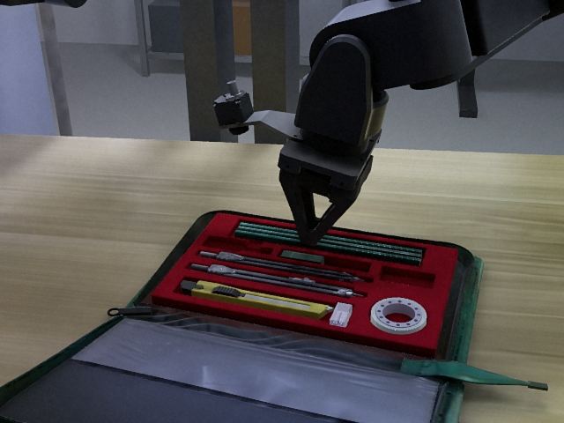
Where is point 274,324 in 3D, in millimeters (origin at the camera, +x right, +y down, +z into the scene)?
(-6, 92, 607)

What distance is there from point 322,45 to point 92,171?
421 mm

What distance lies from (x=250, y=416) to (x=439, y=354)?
17.0cm

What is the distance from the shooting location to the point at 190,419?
0.48 metres

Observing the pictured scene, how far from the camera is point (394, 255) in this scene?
0.68 meters

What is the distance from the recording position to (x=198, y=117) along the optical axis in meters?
1.03

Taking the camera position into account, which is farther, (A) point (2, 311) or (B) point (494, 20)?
(A) point (2, 311)

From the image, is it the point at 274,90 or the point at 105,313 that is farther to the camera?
the point at 274,90

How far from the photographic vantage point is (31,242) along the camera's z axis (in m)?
0.74

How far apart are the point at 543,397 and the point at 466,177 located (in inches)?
14.28

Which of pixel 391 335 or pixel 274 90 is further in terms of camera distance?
pixel 274 90

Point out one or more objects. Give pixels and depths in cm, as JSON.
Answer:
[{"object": "silver compass", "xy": [230, 256], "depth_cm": 68.1}, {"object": "green pencil", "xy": [371, 249], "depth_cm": 69.3}, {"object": "small clear box", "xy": [343, 315], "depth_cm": 60.2}, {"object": "white tape roll", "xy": [378, 314], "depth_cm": 60.0}]

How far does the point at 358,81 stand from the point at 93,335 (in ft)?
0.92

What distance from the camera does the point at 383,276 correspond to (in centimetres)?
66.6

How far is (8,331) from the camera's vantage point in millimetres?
616

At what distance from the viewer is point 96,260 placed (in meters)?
0.71

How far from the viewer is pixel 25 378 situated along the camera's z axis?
1.645ft

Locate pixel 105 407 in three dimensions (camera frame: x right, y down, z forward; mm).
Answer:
(-115, 127, 485)
